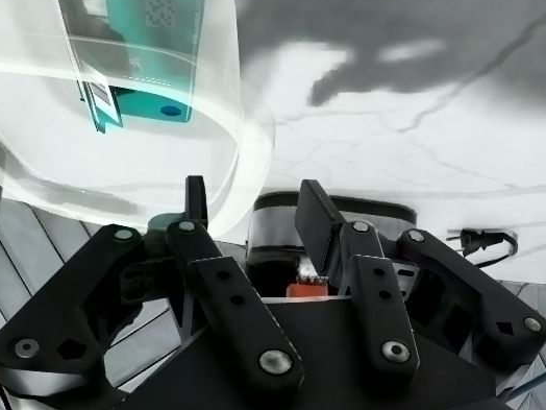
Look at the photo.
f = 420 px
The spot at pixel (352, 201) and the dark blue cable @ (514, 394): distance, in millimetres?

276

How far from the camera would you say the dark blue cable @ (514, 394) is, in millimetres?

365

what is distance between the spot at pixel (301, 93) and the spot at pixel (498, 344)
(Unit: millimetres)

145

depth from camera for the spot at pixel (236, 237)
(Unit: millimetres)

512

The spot at pixel (519, 234) is it farther from camera than the spot at pixel (345, 107)?

Yes.

Quick check: how far is the spot at pixel (519, 234) from the spot at pixel (507, 315), in millimetres?

357

How far does the spot at pixel (498, 344) lie from the point of view of this shot, in millimetres?

93

Give the 3D distance separating the spot at pixel (236, 237) and the spot at pixel (345, 107). (Unit: millimetres)

326

